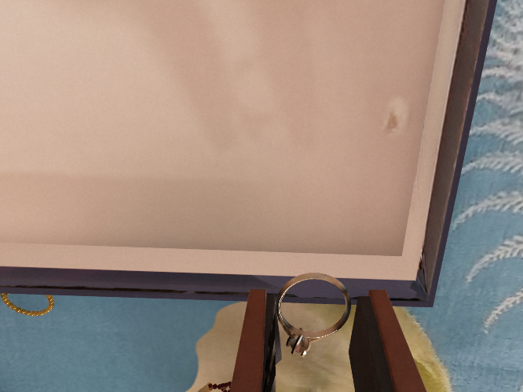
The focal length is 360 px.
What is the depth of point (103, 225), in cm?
14.5
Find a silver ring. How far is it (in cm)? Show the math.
Location: (300, 343)
Edge pixels: (283, 328), (342, 284)
Span in pixels = sqrt((342 - 283)^2 + (328 - 284)^2) = 74 px
Real span: about 2.1 cm
Distance from the camera = focal length * real span / span in pixels = 360 * 2.1 / 74 = 10.2 cm
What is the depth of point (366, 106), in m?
0.13
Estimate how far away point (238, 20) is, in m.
0.12
